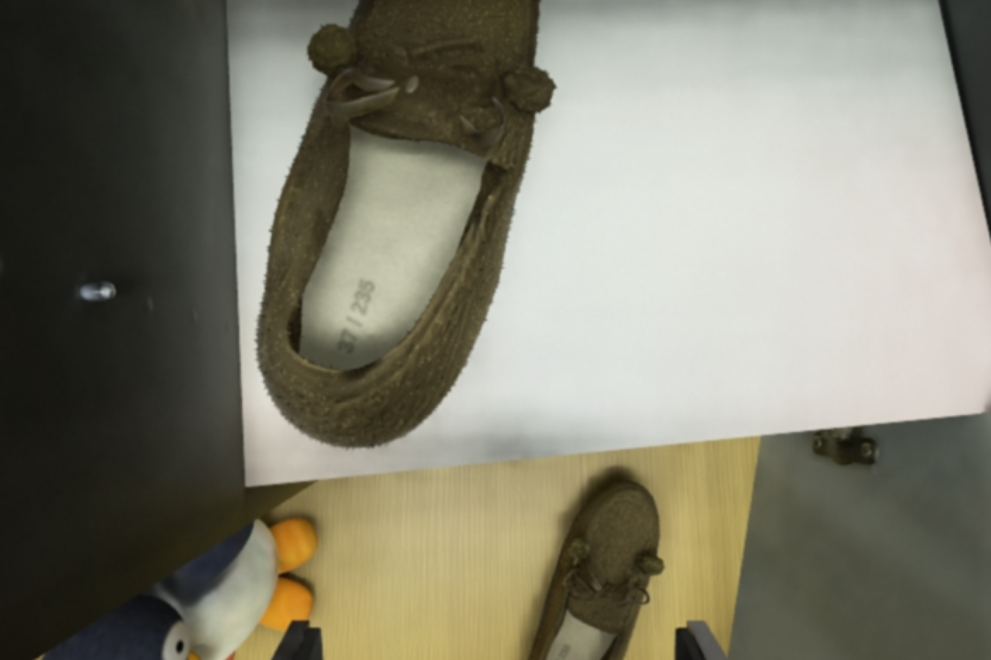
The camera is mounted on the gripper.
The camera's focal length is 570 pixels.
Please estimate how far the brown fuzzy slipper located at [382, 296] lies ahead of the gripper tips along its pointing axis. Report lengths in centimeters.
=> 12.5 cm.
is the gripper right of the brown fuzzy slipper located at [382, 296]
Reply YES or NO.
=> YES.
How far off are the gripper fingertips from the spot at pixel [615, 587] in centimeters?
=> 41.7 cm.
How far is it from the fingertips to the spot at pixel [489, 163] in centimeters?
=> 20.0 cm.
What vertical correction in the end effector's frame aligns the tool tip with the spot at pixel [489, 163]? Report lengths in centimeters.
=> 11.7 cm up.
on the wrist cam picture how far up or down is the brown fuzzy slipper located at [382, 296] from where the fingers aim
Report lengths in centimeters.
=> 6.1 cm up.
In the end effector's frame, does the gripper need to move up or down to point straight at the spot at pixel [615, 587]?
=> Down.
